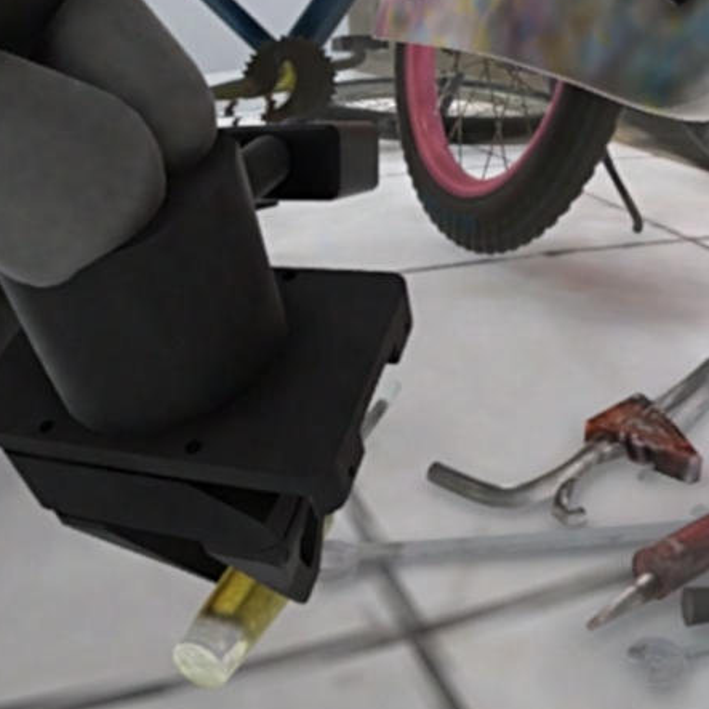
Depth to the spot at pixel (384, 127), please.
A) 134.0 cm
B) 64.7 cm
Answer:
A
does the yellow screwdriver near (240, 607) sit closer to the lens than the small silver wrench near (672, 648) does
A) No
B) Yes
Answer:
B
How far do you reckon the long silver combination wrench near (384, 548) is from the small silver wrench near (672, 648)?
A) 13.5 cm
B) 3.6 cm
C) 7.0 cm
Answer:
A
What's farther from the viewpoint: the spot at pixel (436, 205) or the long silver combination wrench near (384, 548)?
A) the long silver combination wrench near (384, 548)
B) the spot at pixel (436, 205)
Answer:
B
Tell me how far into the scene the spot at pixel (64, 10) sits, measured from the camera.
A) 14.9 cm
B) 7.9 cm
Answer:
A
